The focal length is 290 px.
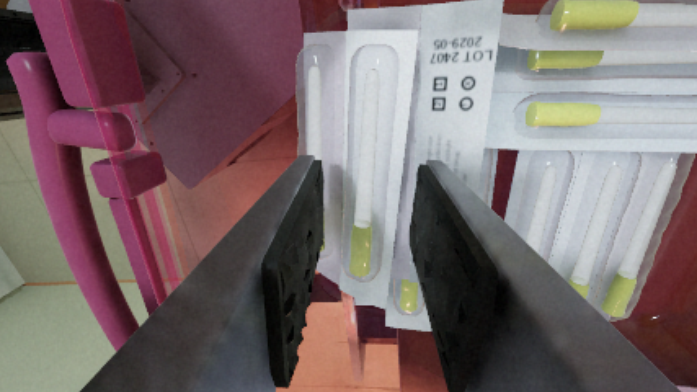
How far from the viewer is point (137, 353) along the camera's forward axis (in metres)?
0.023

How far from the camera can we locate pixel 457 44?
0.072m

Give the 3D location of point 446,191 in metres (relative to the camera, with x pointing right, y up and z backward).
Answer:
(0.019, 0.001, -0.057)

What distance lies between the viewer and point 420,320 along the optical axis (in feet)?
0.388

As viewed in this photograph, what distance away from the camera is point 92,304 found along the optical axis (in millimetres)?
66

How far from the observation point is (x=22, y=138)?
1182 millimetres

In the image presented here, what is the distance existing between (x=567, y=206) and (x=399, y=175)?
0.199 feet

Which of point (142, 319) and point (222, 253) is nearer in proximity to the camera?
point (222, 253)

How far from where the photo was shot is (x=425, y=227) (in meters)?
0.063

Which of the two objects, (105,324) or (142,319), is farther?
(142,319)

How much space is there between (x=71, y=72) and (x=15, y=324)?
1895 mm

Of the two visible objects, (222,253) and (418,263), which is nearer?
(222,253)

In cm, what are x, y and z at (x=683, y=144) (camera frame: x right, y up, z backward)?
(9.4, 1.5, -8.0)

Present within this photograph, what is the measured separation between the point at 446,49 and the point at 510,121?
3.1 centimetres

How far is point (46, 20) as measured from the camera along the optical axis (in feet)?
0.123

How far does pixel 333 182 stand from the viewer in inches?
3.64

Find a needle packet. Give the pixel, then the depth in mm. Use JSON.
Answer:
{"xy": [604, 12], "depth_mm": 67}

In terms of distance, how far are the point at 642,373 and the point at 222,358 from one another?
3.4 centimetres
